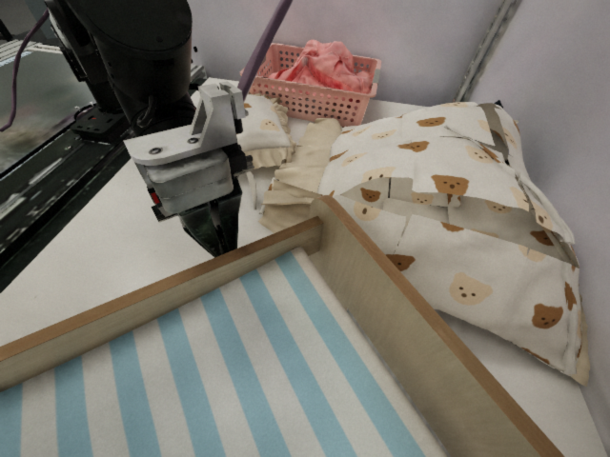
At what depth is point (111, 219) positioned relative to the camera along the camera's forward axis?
41.8 centimetres

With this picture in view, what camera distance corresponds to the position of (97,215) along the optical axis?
1.382 ft

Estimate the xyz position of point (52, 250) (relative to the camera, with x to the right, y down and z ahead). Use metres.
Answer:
(-0.356, 0.032, 0.378)

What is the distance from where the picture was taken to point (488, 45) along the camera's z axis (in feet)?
2.01

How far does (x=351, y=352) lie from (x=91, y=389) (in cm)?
20.4

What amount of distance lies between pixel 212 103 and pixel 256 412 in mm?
212

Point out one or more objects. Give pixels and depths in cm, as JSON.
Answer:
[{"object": "pink plastic basket", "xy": [356, 120], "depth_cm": 60.0}]

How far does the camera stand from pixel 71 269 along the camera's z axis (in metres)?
0.36

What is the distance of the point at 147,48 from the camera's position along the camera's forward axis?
0.502 feet

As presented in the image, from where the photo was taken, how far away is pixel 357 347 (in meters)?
0.22

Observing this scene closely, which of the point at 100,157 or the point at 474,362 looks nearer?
the point at 474,362

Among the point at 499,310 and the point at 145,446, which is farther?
the point at 499,310

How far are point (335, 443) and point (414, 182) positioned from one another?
250 millimetres

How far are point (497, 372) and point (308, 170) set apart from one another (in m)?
0.36

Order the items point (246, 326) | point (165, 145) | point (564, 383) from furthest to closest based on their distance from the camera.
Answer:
point (564, 383) → point (246, 326) → point (165, 145)

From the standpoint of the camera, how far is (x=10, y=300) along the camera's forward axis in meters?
0.33

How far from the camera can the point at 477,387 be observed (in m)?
0.17

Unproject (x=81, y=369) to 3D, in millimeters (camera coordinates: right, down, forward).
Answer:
(-178, 113, 213)
